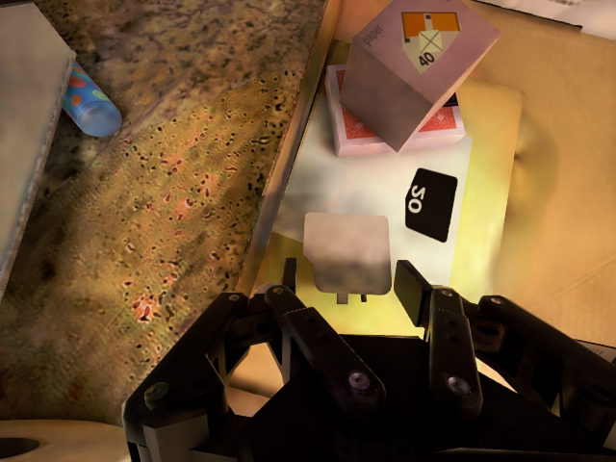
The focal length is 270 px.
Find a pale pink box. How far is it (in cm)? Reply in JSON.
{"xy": [387, 88], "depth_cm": 15.1}
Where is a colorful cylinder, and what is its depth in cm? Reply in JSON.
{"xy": [94, 117], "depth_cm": 21.1}
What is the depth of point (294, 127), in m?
0.209
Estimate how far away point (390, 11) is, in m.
0.146
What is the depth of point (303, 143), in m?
0.208
